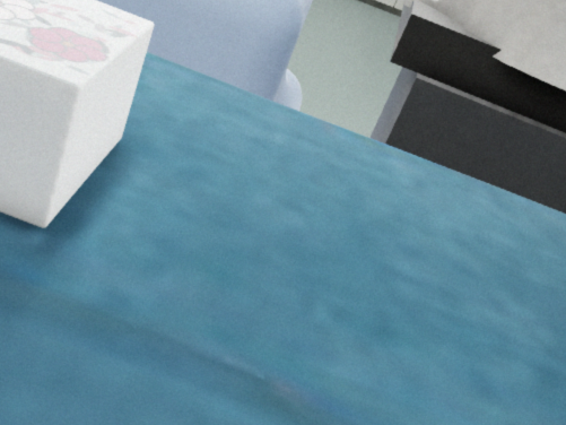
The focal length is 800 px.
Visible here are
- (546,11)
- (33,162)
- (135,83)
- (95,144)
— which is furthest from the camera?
(546,11)

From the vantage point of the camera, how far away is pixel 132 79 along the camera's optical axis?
0.212 meters

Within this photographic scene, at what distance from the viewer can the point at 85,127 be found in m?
0.178

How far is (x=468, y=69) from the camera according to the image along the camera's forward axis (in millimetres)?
418

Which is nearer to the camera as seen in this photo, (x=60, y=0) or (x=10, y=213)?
(x=10, y=213)

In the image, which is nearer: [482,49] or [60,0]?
[60,0]

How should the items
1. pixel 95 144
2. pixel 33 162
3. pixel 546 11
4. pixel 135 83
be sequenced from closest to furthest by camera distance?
pixel 33 162 → pixel 95 144 → pixel 135 83 → pixel 546 11

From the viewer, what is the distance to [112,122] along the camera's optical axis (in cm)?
20.7

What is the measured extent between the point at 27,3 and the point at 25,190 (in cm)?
5.0

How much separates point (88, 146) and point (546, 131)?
288 mm

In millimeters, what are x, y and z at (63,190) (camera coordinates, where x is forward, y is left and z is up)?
(181, 50, 5)

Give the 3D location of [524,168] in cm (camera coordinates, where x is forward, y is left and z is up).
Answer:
(42.4, -12.5, 2.3)

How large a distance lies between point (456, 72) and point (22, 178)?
295 millimetres

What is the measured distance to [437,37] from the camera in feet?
1.357

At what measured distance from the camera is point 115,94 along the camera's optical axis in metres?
0.198

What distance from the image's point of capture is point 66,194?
18.5 cm

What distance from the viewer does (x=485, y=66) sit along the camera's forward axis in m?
0.415

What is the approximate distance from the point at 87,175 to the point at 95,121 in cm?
2.0

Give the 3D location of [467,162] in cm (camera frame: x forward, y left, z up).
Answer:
(42.8, -9.6, 2.6)

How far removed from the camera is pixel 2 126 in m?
0.167

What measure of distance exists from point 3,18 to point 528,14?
298mm
